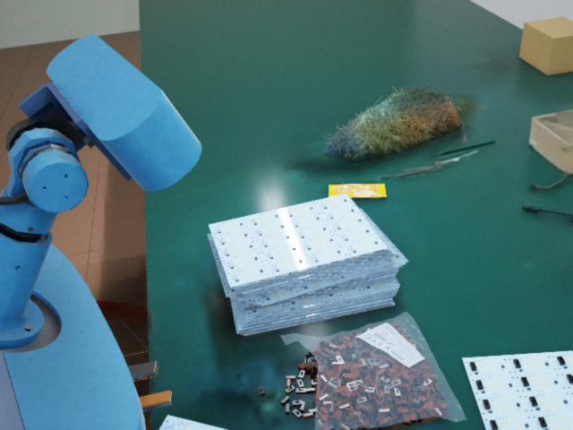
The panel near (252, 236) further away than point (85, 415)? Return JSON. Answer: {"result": true}
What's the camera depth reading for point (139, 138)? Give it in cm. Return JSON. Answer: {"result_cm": 31.8}
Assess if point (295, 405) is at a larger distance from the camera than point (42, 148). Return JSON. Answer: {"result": true}
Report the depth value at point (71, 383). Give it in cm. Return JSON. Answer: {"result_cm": 37.2}
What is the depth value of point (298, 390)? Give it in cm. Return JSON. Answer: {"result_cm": 83.1}
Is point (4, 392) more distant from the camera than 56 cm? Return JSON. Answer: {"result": false}
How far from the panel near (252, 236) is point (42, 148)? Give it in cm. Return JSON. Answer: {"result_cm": 62.0}
